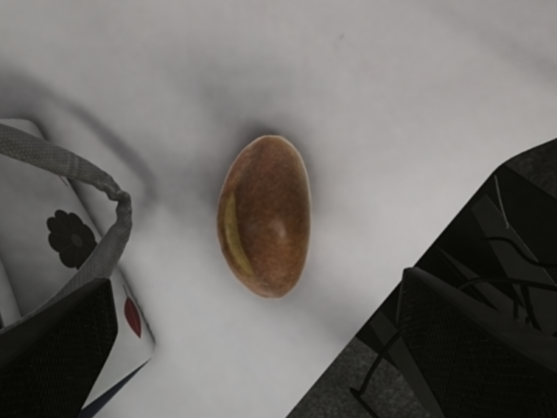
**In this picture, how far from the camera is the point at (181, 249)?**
28.6 cm

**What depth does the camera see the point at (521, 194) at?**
72.5 cm

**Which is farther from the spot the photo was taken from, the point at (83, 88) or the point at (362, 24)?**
the point at (83, 88)

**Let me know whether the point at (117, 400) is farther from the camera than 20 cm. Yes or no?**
yes

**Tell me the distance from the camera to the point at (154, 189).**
28.2 cm

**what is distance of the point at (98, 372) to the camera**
10.5 cm

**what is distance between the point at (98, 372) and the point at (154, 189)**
19.7 cm

